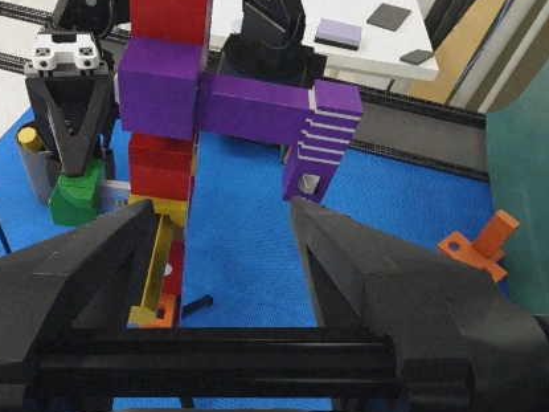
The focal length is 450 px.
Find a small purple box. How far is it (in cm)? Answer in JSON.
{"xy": [328, 32], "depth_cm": 91.8}
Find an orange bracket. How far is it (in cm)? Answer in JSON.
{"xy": [484, 245], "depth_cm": 44.6}
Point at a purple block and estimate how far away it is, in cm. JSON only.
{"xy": [222, 110], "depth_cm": 18.1}
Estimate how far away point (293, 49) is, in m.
0.60
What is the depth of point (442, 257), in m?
0.10
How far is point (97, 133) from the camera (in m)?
0.33
